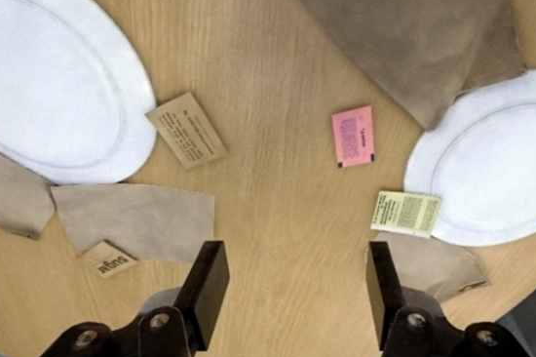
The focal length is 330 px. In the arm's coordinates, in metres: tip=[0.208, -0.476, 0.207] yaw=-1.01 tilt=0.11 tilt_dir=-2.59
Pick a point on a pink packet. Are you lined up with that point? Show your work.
Pink packet: at (360, 123)
Where the gripper would land: (306, 109)
Error right in the image ≈ 0.046 m
Error up in the image ≈ -0.011 m
Image right, in the arm's axes = (cos(yaw), sin(yaw)) = (cos(-1.01), sin(-1.01)) = (0.532, -0.847)
Image up, in the arm's axes = (-sin(yaw), cos(yaw)) = (0.847, 0.532)
Move = error right * image right + error up * image up = 0.046 * (0.532, -0.847) + (-0.011) * (0.847, 0.532) = (0.015, -0.045) m
Goal = tip + move = (0.208, -0.476) + (0.015, -0.045) = (0.223, -0.521) m
Length of the move = sqrt(0.015^2 + (-0.045)^2) = 0.047 m
Lined up (within 0.02 m)? 0.047 >= 0.02, so no
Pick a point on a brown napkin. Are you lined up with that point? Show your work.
Brown napkin: at (88, 208)
Where the gripper would land: (306, 109)
Error right in the image ≈ -0.226 m
Error up in the image ≈ -0.102 m
Image right, in the arm's axes = (cos(yaw), sin(yaw)) = (cos(-1.01), sin(-1.01)) = (0.532, -0.847)
Image up, in the arm's axes = (-sin(yaw), cos(yaw)) = (0.847, 0.532)
Move = error right * image right + error up * image up = -0.226 * (0.532, -0.847) + (-0.102) * (0.847, 0.532) = (-0.207, 0.137) m
Goal = tip + move = (0.208, -0.476) + (-0.207, 0.137) = (0.001, -0.339) m
Length of the move = sqrt((-0.207)^2 + 0.137^2) = 0.248 m
Lined up (within 0.02 m)? 0.248 >= 0.02, so no
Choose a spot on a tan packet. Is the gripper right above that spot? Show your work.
Tan packet: at (183, 135)
Where the gripper would land: (306, 109)
Error right in the image ≈ -0.108 m
Error up in the image ≈ -0.021 m
Image right, in the arm's axes = (cos(yaw), sin(yaw)) = (cos(-1.01), sin(-1.01)) = (0.532, -0.847)
Image up, in the arm's axes = (-sin(yaw), cos(yaw)) = (0.847, 0.532)
Move = error right * image right + error up * image up = -0.108 * (0.532, -0.847) + (-0.021) * (0.847, 0.532) = (-0.075, 0.080) m
Goal = tip + move = (0.208, -0.476) + (-0.075, 0.080) = (0.133, -0.396) m
Length of the move = sqrt((-0.075)^2 + 0.080^2) = 0.110 m
Lined up (within 0.02 m)? 0.110 >= 0.02, so no
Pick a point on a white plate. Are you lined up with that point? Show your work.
White plate: at (506, 166)
Where the gripper would land: (306, 109)
Error right in the image ≈ 0.183 m
Error up in the image ≈ -0.049 m
Image right, in the arm's axes = (cos(yaw), sin(yaw)) = (cos(-1.01), sin(-1.01)) = (0.532, -0.847)
Image up, in the arm's axes = (-sin(yaw), cos(yaw)) = (0.847, 0.532)
Move = error right * image right + error up * image up = 0.183 * (0.532, -0.847) + (-0.049) * (0.847, 0.532) = (0.056, -0.181) m
Goal = tip + move = (0.208, -0.476) + (0.056, -0.181) = (0.264, -0.657) m
Length of the move = sqrt(0.056^2 + (-0.181)^2) = 0.189 m
Lined up (within 0.02 m)? 0.189 >= 0.02, so no
